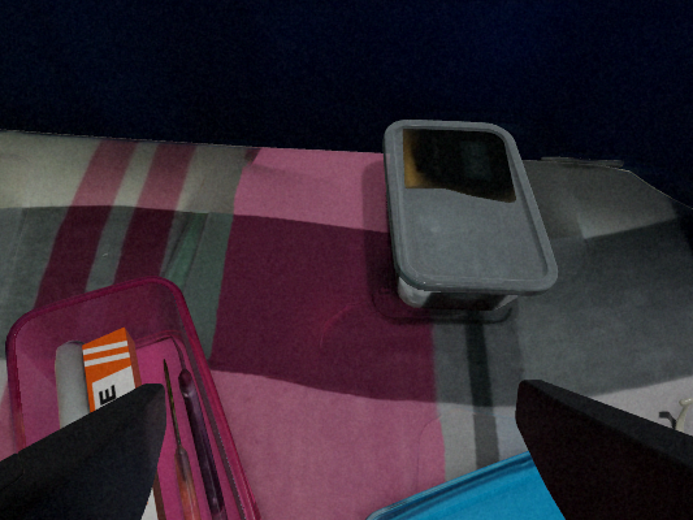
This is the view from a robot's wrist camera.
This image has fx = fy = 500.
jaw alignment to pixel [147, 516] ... left: 0.088 m, then down: 0.145 m
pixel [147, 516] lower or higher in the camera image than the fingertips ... lower
